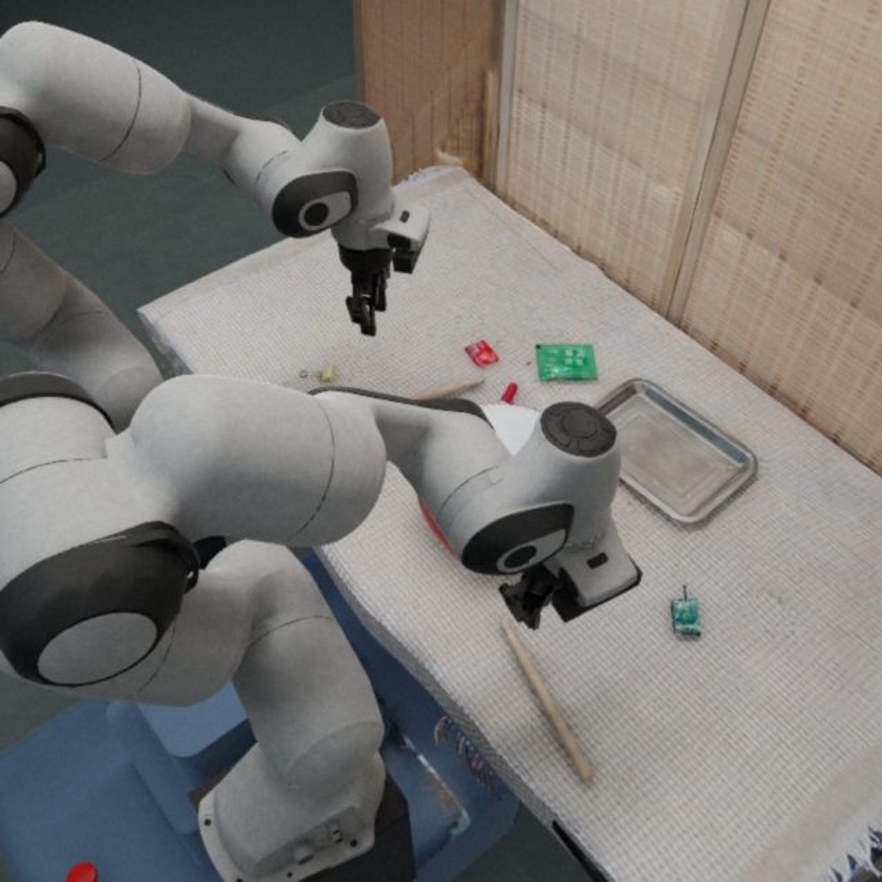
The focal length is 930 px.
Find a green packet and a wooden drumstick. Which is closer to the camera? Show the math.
Green packet: at (576, 356), depth: about 158.8 cm
Wooden drumstick: at (550, 707), depth: about 117.4 cm
Compare the depths: 117.4 < 158.8
Closer to the camera: wooden drumstick
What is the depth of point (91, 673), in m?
0.54
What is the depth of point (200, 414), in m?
0.57
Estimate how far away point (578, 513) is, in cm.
85.3
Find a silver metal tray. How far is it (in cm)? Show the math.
Position in the image: (678, 472)
Endpoints: (598, 399), (728, 497)
Size in pixels = sqrt((728 - 598)^2 + (497 - 399)^2) = 163 px
True size: about 25.8 cm
Distance = focal length * true size / size in pixels = 930 * 25.8 / 163 = 147.2 cm
